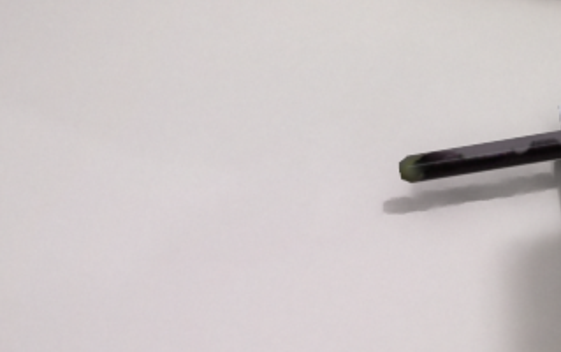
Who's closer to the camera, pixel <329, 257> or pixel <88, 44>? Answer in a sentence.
Between pixel <329, 257> and pixel <88, 44>, the one closer to the camera is pixel <329, 257>.
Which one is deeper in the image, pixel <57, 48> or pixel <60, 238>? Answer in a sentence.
Of the two, pixel <60, 238> and pixel <57, 48>, the farther is pixel <57, 48>.
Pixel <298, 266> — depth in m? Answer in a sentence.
Measured from the camera, pixel <298, 266> is 0.457 m away.
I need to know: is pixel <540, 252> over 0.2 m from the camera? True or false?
True.
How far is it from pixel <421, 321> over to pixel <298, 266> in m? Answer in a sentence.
Going straight from pixel <421, 321> to pixel <298, 266> covers 0.051 m.
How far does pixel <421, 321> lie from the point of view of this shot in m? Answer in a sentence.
In camera coordinates, pixel <421, 321> has a depth of 0.423 m.
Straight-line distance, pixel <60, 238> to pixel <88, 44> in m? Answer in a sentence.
A string stretched from pixel <60, 238> to pixel <88, 44> would measure 0.135 m.
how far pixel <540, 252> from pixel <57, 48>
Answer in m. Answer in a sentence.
The estimated distance from pixel <57, 48> to pixel <540, 252> is 0.258 m.
